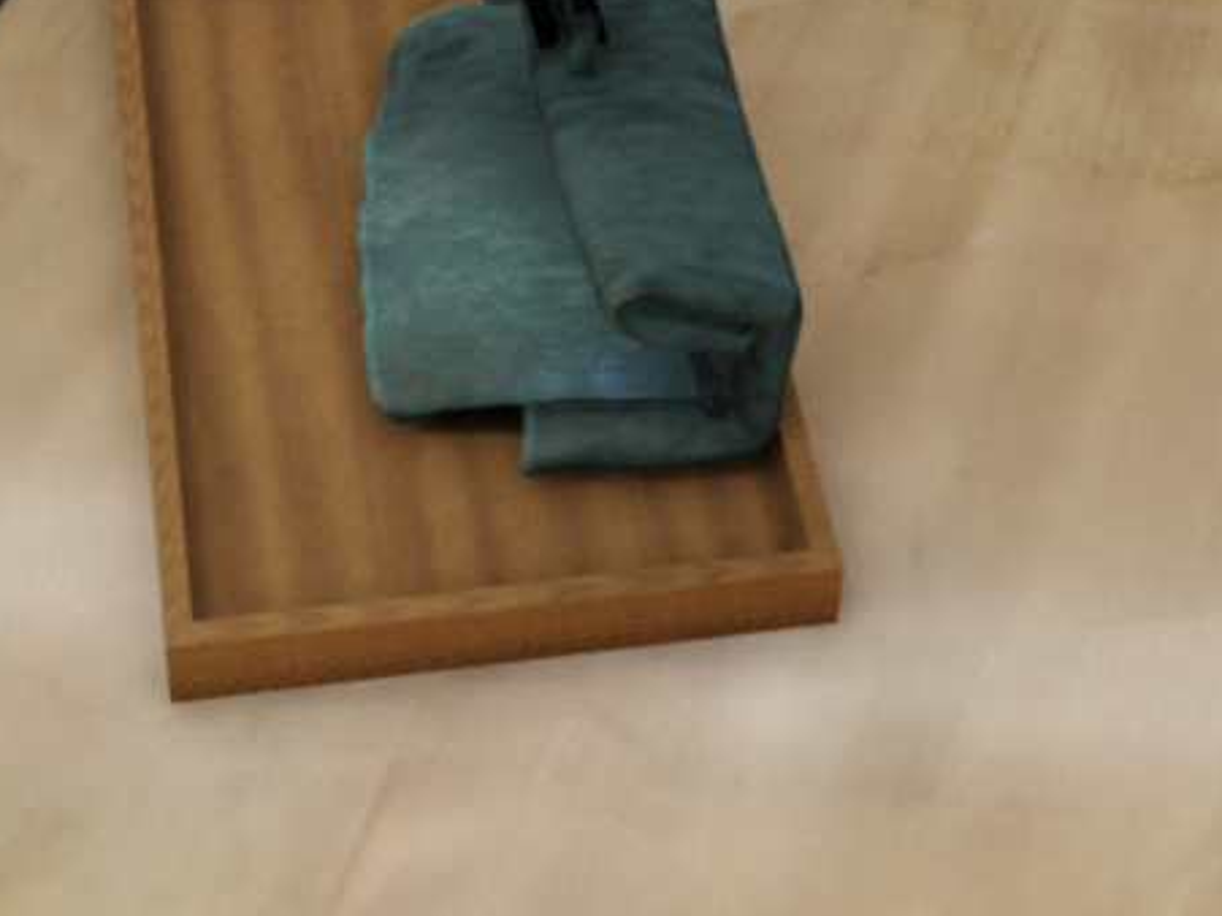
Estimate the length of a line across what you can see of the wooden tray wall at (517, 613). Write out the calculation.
Actual size ≈ 18.2 cm
Opposite edges: (165, 655), (815, 578)
Size in the image = √((815 - 165)² + (655 - 578)²) = 655 px
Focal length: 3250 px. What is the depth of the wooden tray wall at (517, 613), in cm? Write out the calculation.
Distance = focal length · actual size / size in the image = 3250 · 18.2 / 655 = 90.3 cm
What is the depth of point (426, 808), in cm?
88.5
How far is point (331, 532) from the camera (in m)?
0.940
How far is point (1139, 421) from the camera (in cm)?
101.1
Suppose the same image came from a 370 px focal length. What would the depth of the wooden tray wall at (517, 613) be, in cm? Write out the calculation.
Distance = focal length · actual size / size in the image = 370 · 18.2 / 655 = 10.3 cm
